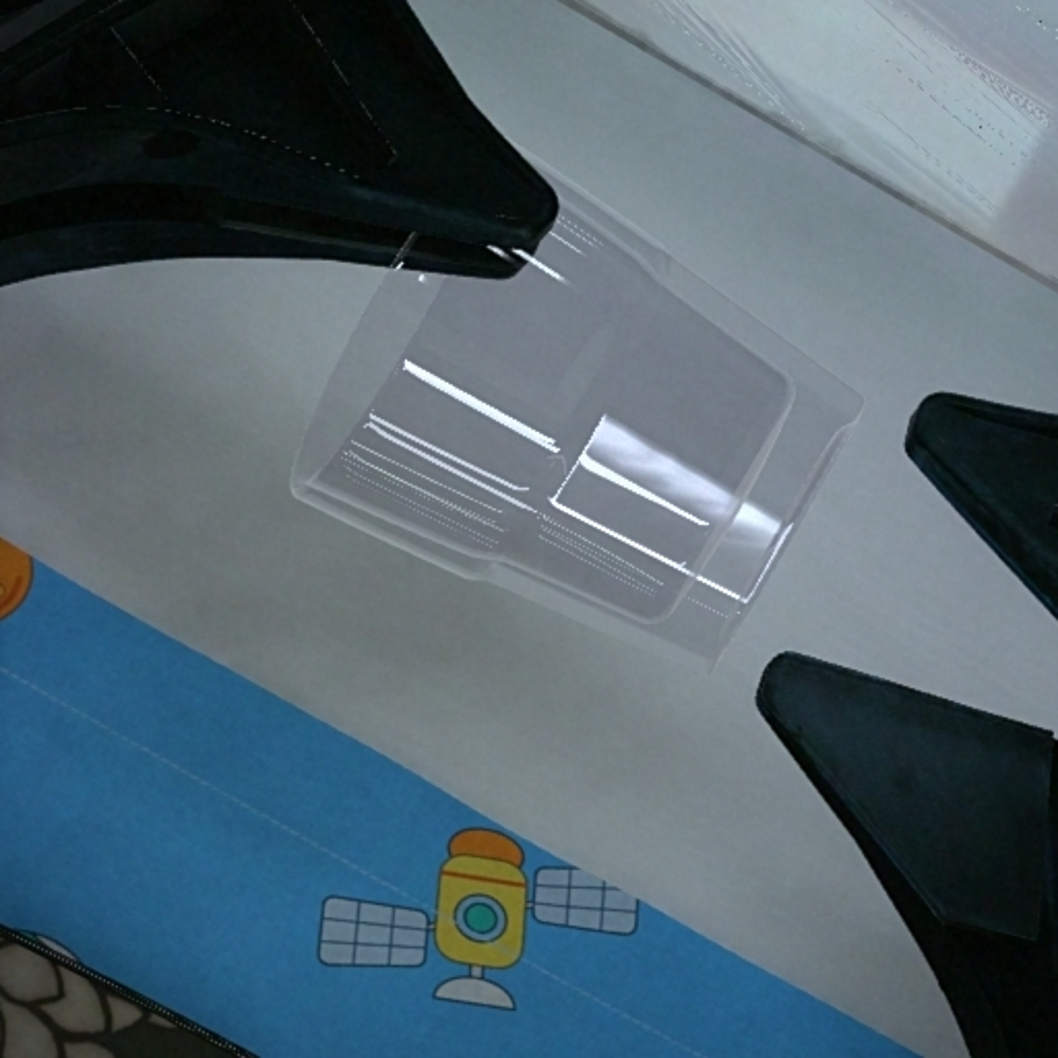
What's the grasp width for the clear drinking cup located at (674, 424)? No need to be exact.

approximately 9cm

